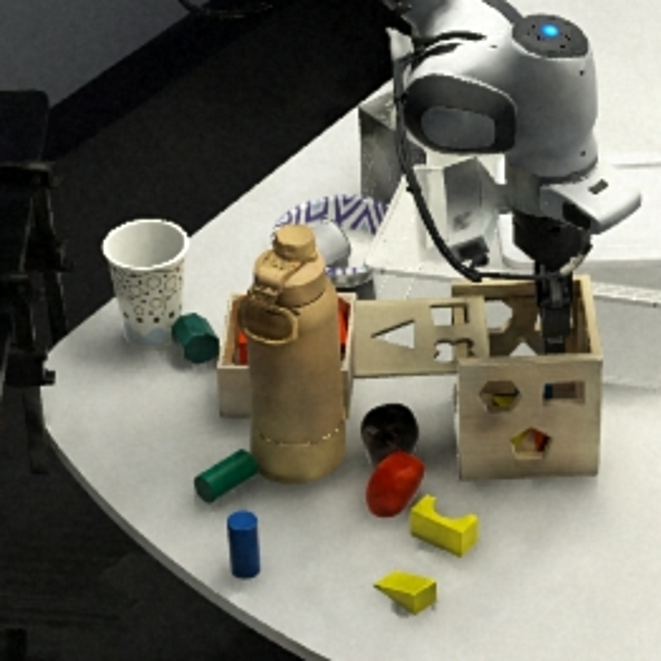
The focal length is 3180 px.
what's the real distance the paper cup near 152,253 to the blue cylinder block near 240,548
(Unit: metres) About 0.45 m apart.
How far is the blue cylinder block near 240,548 from me, looking through this camera (metres)? It's about 2.99 m away.
How much distance separates the camera from the wooden shape sorter cube near 573,387 (metres)? Estimated at 3.21 m.
How far away does the spot at 13,626 sit from the point where this was shot (metres)? I'd say 4.01 m.
please estimate depth for the tan water bottle near 314,422
(Unit: metres) Around 3.07 m.
What's the 3D distance the red rounded toy near 397,480 to the wooden shape sorter cube near 573,387 (metres)? roughly 0.25 m
Guess how far the spot at 180,185 is from the lens. (Unit: metres) I'd say 4.80 m.
